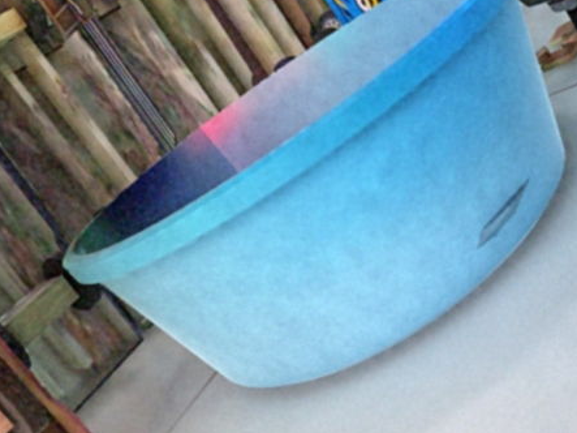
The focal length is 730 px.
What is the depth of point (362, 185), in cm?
31.8
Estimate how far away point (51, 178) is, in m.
0.66
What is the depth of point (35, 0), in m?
0.64
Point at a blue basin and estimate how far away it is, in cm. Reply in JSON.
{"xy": [285, 211], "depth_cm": 31.7}
